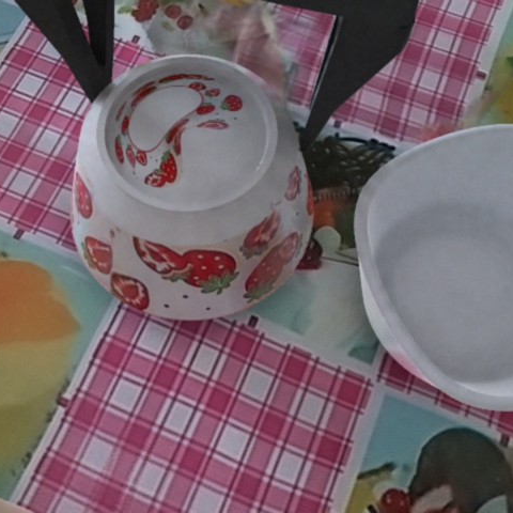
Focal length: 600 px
The true width of the strawberry pattern bowl at pixel column 177, row 130 is 10.2 centimeters.
Measured from the camera, the white square bowl at pixel column 472, row 304 is 28.0 centimeters away.
The strawberry pattern bowl at pixel column 177, row 130 appears at a camera distance of 22.9 centimeters.
